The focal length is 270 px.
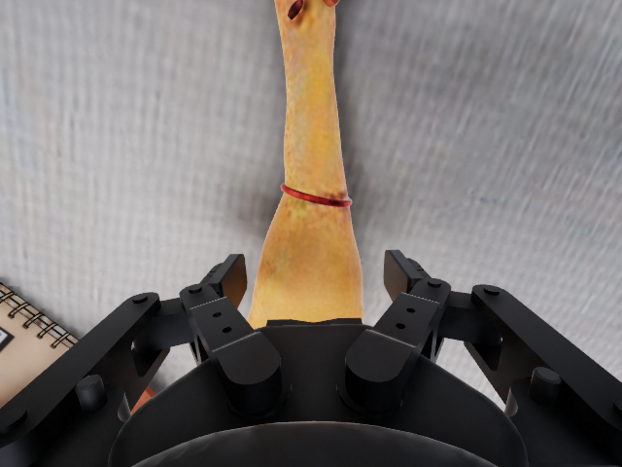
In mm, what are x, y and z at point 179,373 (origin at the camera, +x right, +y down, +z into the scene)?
(-110, 116, 227)

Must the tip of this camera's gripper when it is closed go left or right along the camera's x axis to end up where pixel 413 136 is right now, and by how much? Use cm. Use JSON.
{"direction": "right", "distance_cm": 6.2}

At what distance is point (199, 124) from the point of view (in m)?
0.168

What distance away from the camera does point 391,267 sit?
0.137 m

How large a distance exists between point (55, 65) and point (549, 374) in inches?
10.26

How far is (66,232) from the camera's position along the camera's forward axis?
0.190 metres

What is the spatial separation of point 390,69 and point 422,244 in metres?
0.113

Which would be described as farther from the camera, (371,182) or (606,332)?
(606,332)

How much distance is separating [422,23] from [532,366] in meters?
0.172

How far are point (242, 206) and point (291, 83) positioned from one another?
0.083 metres

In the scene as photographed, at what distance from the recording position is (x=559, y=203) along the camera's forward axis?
7.19 inches

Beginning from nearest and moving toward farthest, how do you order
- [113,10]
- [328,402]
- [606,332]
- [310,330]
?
1. [328,402]
2. [310,330]
3. [113,10]
4. [606,332]

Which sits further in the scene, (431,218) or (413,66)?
(431,218)

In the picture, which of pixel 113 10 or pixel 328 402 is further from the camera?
pixel 113 10

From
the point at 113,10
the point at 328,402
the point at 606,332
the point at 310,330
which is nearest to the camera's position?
the point at 328,402

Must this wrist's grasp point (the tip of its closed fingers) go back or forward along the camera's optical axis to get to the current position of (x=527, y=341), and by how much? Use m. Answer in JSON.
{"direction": "back", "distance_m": 0.081}

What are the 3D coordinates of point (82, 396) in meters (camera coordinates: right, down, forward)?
(-0.054, 0.038, 0.064)

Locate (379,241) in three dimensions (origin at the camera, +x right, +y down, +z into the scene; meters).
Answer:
(0.048, 0.006, 0.191)

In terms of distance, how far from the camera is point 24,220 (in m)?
0.187

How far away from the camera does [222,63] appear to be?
6.23 inches

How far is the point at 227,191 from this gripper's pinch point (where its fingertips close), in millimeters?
78

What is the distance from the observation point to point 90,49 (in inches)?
6.15

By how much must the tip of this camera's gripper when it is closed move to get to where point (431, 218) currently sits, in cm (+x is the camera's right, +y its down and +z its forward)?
(8.0, -2.9, 3.1)

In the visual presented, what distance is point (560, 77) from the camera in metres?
0.160

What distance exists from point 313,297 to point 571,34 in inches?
8.12

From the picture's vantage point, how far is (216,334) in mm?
73

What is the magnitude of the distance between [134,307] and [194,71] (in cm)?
13.7
